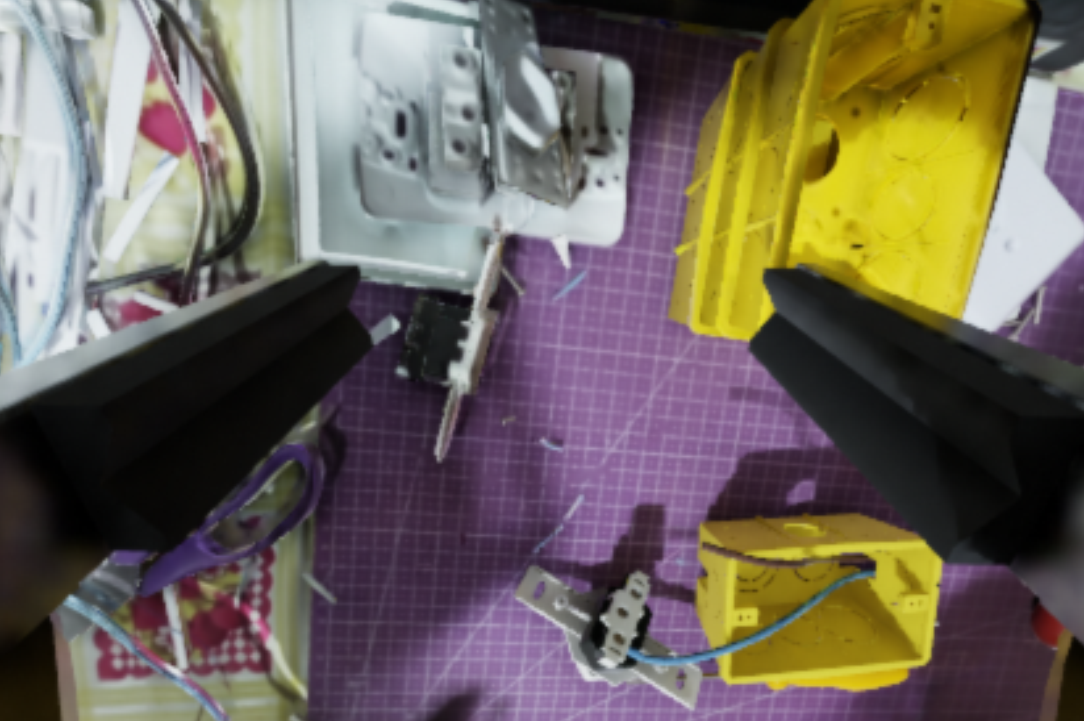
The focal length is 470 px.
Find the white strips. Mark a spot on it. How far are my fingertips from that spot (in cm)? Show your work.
Where the fingertips would meet: at (560, 286), depth: about 12.8 cm
White strips: at (27, 267), depth: about 19.3 cm
Ahead = object depth - fingertip depth = 19.3 - 12.8 = 6.5 cm
Right of the fingertips: about -21.7 cm
Down from the fingertips: about -2.2 cm
Straight-line distance = sqrt(ahead^2 + right^2 + down^2) = sqrt(6.5^2 + (-21.7)^2 + (-2.2)^2) = 22.8 cm
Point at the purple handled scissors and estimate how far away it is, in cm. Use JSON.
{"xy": [96, 590], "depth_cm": 21.2}
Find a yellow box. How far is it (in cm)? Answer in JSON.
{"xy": [874, 19], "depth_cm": 14.2}
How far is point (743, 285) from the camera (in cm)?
16.3
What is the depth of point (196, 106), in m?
0.20
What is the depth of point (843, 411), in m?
0.08
